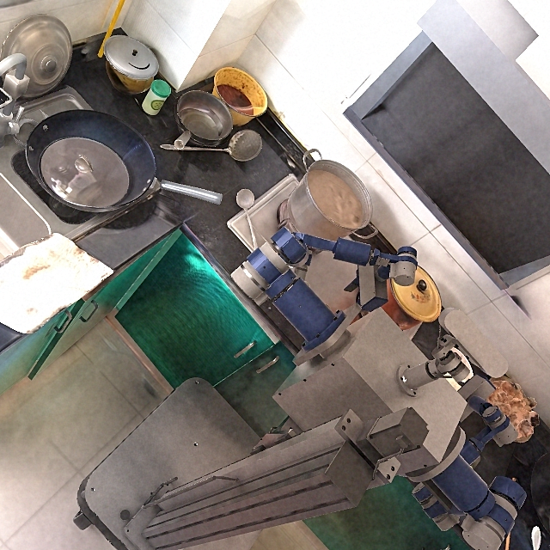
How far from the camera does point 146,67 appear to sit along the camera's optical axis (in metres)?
1.763

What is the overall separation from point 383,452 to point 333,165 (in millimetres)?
1111

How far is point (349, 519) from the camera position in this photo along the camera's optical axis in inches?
81.97

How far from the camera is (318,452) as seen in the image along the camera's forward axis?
3.590 feet

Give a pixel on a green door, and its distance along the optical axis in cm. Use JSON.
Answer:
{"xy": [195, 302], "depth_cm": 188.7}

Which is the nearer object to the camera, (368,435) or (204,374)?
(368,435)

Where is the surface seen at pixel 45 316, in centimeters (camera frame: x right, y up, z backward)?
(-54.1, -9.8, -136.4)

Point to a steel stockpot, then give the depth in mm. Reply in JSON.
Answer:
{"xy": [314, 199], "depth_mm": 1817}

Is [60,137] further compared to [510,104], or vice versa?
[60,137]

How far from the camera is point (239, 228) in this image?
5.955 ft

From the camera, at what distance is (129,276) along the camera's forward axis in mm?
1797

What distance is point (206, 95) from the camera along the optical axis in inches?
74.73

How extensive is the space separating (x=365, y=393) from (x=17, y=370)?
1.136m

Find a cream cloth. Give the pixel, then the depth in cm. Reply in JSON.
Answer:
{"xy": [48, 274], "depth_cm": 142.0}

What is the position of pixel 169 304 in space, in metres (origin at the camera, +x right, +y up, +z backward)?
(-0.360, -0.101, -1.978)

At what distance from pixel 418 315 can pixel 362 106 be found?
0.679 m

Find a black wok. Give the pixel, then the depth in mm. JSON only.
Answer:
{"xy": [145, 172], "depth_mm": 1662}

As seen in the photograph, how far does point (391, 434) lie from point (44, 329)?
0.976 meters

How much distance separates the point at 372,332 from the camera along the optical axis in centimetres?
118.0

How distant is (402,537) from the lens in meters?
1.961

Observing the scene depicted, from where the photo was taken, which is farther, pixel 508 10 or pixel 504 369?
pixel 508 10
